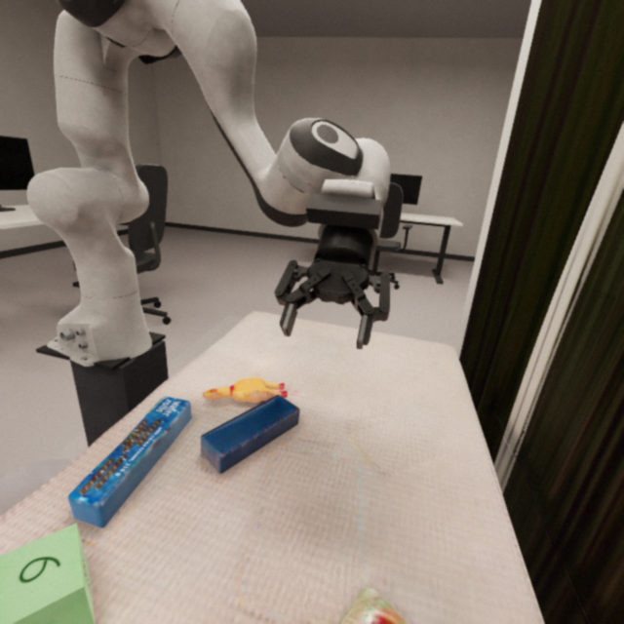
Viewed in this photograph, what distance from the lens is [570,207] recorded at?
0.942 meters

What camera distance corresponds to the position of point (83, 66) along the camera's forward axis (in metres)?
0.562

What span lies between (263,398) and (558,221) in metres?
0.956

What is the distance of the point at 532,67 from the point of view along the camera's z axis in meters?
1.112

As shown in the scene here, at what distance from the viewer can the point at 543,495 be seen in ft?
3.015

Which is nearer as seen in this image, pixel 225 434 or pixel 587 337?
pixel 225 434

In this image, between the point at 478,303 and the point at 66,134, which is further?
the point at 478,303

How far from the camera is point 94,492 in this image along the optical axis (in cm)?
40.9

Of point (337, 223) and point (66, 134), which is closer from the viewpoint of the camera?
point (337, 223)

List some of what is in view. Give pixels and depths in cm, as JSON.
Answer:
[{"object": "orange rubber chicken", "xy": [252, 385], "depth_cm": 63.8}, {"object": "dark blue box", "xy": [254, 433], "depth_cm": 52.8}, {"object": "blue long cookie package", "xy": [136, 457], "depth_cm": 46.3}]

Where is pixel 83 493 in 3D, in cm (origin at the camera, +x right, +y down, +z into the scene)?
(-26.9, 21.4, 40.7)

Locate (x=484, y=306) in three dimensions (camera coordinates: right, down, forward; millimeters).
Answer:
(666, -21, 1338)

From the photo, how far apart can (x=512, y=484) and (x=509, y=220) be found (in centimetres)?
87.1

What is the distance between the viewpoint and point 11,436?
58.07 inches

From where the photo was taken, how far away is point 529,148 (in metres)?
1.109

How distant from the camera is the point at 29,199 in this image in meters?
0.578

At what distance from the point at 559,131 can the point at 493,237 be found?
15.19 inches

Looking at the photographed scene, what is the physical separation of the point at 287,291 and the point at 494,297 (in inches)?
41.72
